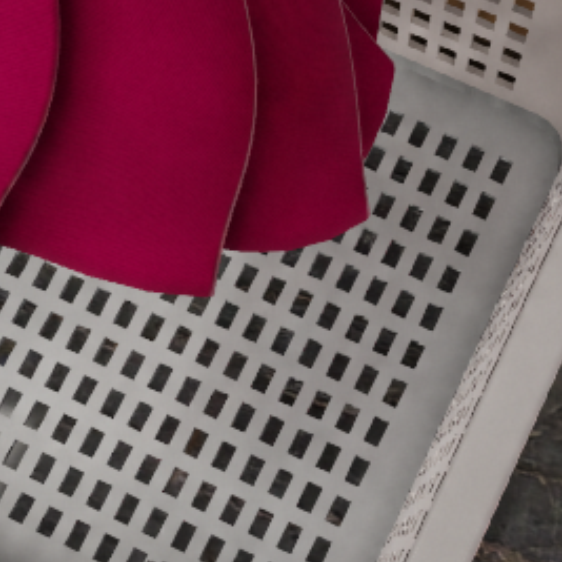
Q: Which one is less deep in the scene, point <236, 400> or point <203, 201>? Reply in plain English.
A: Point <203, 201> is closer to the camera.
Q: Which one is less deep in the scene, point <5, 158> or point <548, 403>? Reply in plain English.
A: Point <5, 158> is closer to the camera.
Q: Which one is less deep in the scene, point <158, 19> or point <405, 15>? Reply in plain English.
A: Point <158, 19> is closer to the camera.
Q: how far away is point <289, 504> from the camera in this shot
Reply in plain English.
A: 16.5 inches or so.
